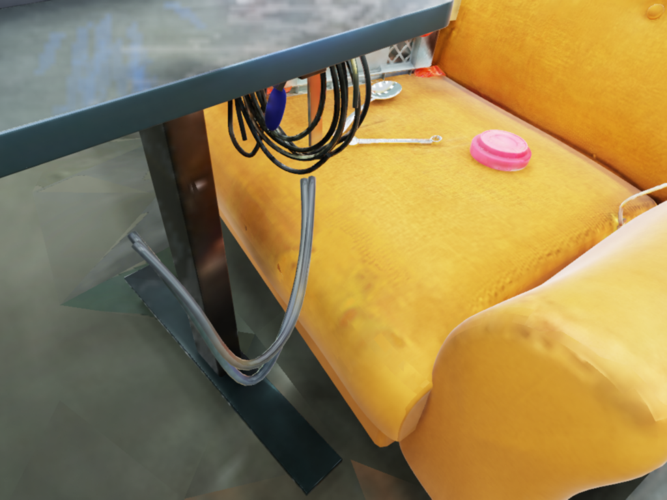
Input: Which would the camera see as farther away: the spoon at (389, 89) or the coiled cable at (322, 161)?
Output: the spoon
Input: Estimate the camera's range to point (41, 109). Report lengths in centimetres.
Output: ~18.7cm
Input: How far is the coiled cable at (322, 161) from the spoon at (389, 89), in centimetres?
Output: ~49.3cm
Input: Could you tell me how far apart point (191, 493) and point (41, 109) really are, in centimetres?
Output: ~75.8cm
